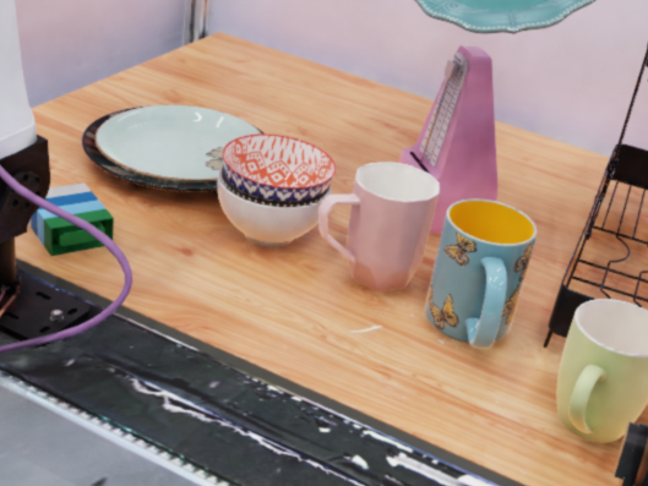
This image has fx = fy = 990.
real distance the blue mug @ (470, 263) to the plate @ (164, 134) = 47.9 cm.
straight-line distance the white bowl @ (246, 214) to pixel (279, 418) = 25.4 cm.
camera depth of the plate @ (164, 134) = 120.2 cm.
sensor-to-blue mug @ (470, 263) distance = 88.4 cm.
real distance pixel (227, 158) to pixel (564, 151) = 55.5 cm.
